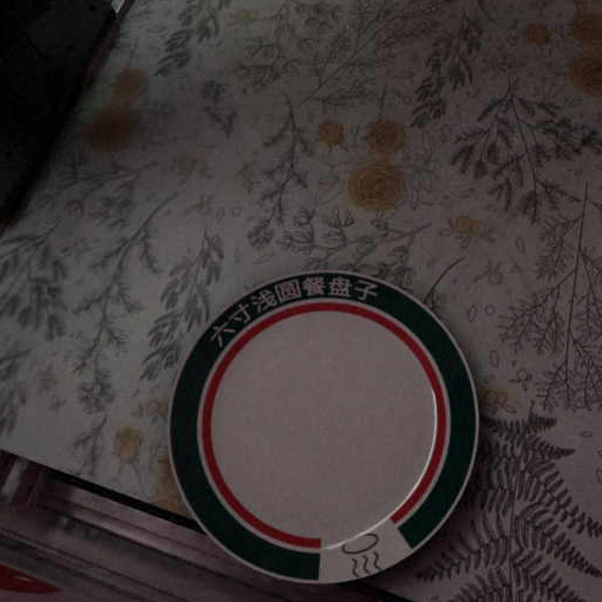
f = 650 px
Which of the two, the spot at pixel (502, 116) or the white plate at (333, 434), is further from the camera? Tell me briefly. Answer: The spot at pixel (502, 116).
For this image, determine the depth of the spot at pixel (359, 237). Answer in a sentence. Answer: The spot at pixel (359, 237) sits about 43.9 centimeters away.
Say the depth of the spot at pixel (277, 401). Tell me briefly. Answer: Close to 40.1 centimeters.
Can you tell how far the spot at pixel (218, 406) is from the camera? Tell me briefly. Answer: Estimated at 40.4 centimeters.
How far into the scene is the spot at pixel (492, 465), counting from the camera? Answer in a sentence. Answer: It's about 37.5 centimeters away.
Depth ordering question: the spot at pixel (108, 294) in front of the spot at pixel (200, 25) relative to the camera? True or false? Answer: True
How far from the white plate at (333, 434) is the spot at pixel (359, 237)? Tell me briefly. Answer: About 13.3 centimeters, straight-line.
